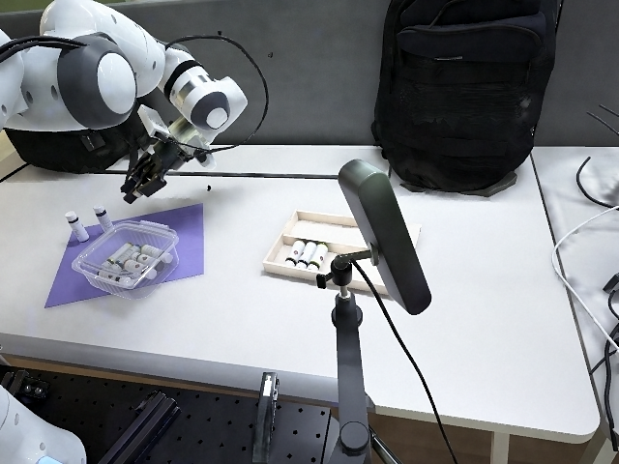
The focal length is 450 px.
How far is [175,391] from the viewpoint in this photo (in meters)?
0.637

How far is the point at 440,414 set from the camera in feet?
2.095

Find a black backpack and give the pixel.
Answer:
[452, 71]

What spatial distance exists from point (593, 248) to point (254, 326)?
652 mm

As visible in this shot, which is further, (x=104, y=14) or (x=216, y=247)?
(x=216, y=247)

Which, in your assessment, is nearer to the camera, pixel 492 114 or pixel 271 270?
pixel 271 270

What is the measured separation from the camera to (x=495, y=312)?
29.99 inches

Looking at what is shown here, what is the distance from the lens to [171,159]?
3.228ft

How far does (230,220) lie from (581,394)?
756 mm

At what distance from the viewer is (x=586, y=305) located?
2.460 ft

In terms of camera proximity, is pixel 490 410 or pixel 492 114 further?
pixel 492 114

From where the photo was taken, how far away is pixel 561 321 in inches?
28.84

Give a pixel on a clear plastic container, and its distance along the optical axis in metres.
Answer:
[108,252], 0.912 metres

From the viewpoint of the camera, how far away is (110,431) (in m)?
0.602

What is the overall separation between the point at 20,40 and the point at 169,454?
503mm

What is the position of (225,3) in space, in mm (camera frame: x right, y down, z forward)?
(-206, -563, 1099)

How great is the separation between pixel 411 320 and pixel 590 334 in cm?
27.6

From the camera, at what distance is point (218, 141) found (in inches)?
54.01

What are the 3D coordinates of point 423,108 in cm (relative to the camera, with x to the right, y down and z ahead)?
(25.2, -27.4, 99.2)
